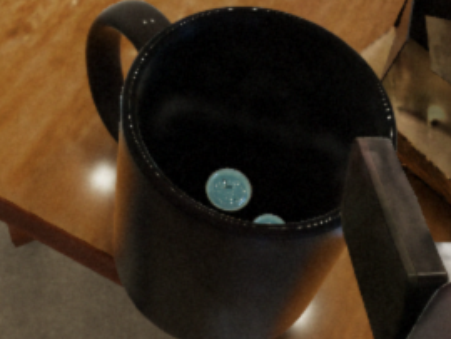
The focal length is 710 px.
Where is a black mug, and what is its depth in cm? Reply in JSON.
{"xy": [279, 127], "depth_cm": 27.1}
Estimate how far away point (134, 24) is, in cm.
23.9
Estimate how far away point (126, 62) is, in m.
0.337
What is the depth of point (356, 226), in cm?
13.1
